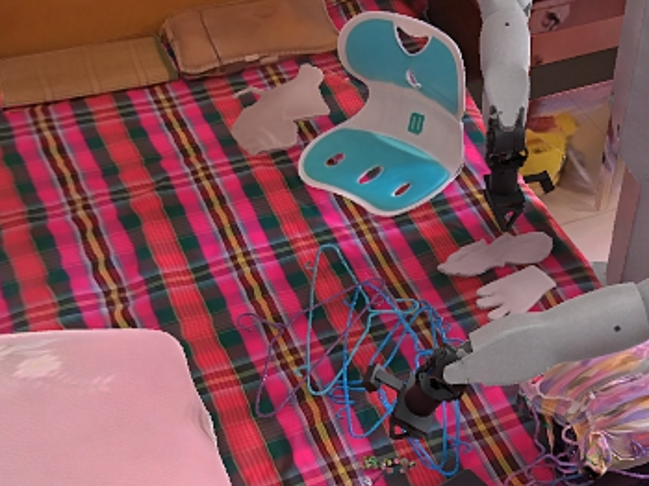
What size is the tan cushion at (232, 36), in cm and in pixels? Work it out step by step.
Real size ≈ 42.6 cm
Opposite edges: (174, 51), (327, 13)
Size in pixels = sqrt((327 - 174)^2 + (51 - 13)^2) = 158 px
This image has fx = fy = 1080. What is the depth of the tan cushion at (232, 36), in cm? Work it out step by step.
Distance from the camera = focal length * real size / size in pixels = 1080 * 42.6 / 158 = 291.2 cm
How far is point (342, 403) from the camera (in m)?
2.083
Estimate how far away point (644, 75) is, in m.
2.000
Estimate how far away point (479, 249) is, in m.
2.370
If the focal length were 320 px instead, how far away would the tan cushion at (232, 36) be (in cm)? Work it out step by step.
Distance from the camera = focal length * real size / size in pixels = 320 * 42.6 / 158 = 86.3 cm
